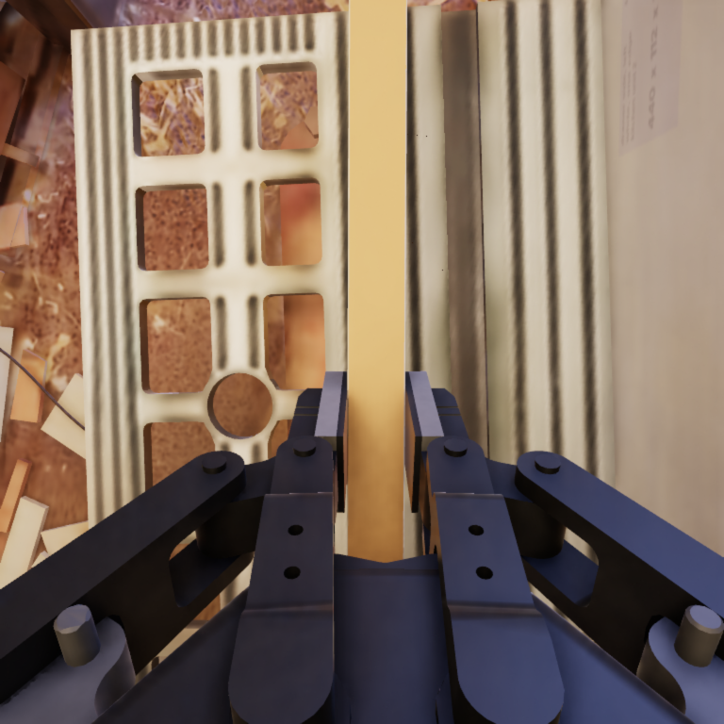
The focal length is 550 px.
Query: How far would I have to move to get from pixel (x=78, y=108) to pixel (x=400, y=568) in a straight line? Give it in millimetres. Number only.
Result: 292
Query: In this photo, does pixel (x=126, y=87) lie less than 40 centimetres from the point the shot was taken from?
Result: Yes.
